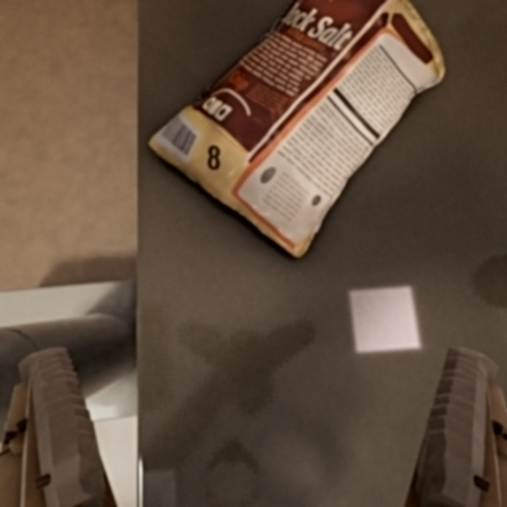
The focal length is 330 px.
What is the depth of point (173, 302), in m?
0.294
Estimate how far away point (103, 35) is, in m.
1.289
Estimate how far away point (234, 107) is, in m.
0.273
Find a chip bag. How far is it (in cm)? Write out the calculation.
Pixel: (320, 121)
Edges: (249, 50), (372, 148)
Apparent span = √((372 - 249)² + (148 - 50)²) = 157 px
Actual span ≈ 14.3 cm
Depth = focal length · actual span / apparent span = 330 · 14.3 / 157 = 30.1 cm
